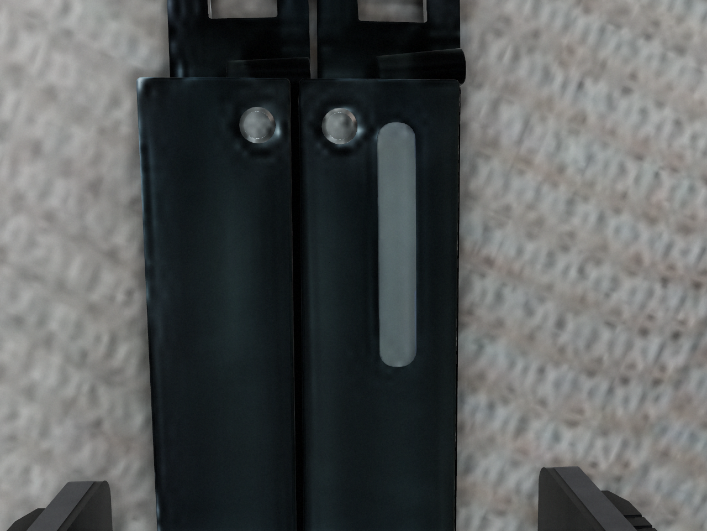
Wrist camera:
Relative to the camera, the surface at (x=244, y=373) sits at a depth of 0.14m.
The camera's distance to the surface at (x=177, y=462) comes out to 0.14m.
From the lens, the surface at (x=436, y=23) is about 0.14m away.
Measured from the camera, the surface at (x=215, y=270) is 0.14m away.
